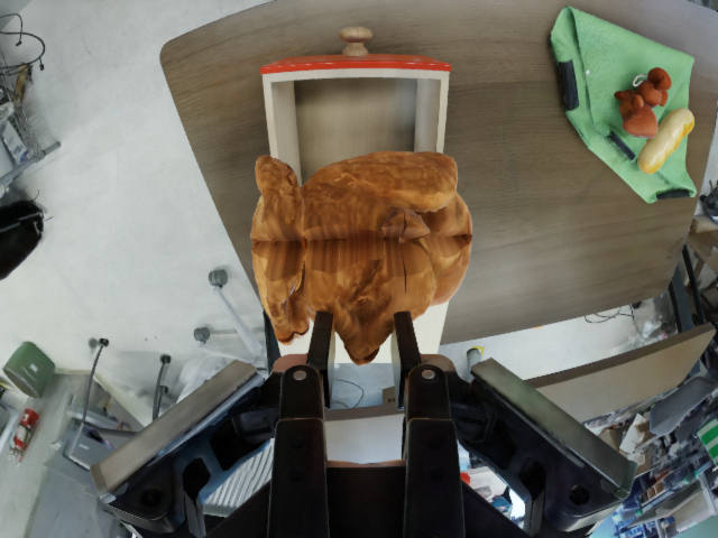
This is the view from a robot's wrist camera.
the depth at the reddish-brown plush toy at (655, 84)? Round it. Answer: 0.21 m
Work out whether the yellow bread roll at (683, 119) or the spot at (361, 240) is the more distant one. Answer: The yellow bread roll at (683, 119)
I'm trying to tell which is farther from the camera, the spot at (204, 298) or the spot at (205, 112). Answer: The spot at (204, 298)
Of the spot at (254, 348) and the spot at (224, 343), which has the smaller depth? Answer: The spot at (254, 348)
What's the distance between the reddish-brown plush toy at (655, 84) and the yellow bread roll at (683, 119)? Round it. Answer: 0.09 m
